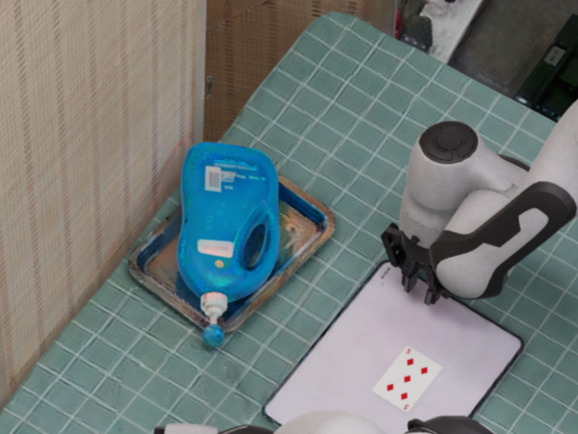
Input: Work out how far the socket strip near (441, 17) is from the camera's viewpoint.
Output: 4.26 meters from the camera.
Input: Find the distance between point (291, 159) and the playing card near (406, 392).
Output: Looks like 0.40 meters.
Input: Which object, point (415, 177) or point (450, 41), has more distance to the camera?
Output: Point (450, 41), by depth.
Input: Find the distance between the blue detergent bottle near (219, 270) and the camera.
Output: 3.00 meters or so.
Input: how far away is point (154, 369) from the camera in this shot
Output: 2.98 meters.
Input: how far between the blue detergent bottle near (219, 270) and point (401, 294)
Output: Approximately 0.25 meters.
